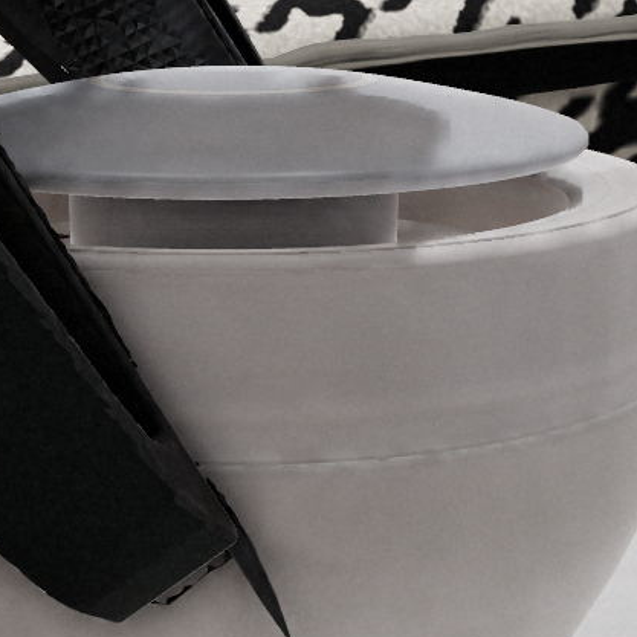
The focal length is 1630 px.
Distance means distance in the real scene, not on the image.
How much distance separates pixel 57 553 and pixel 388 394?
0.025m

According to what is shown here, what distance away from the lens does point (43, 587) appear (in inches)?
4.36

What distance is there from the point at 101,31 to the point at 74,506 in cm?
9.2

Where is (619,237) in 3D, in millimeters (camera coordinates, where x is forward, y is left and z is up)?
(125, -22, 6)

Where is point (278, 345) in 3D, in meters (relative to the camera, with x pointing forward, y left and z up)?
(0.112, 0.003, -0.002)

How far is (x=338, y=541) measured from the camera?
11.6 centimetres

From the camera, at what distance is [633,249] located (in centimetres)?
12.7

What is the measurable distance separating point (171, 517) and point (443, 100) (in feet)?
0.162

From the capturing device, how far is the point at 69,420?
0.105 m

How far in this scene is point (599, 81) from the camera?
309 millimetres

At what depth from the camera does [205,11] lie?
0.185 m

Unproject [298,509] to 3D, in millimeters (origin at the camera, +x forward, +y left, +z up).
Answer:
(114, 1, -13)

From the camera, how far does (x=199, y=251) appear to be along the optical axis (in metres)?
0.113

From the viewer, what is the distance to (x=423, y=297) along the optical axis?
11.4 centimetres

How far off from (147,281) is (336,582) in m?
0.026

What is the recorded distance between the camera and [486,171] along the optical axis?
4.91 inches
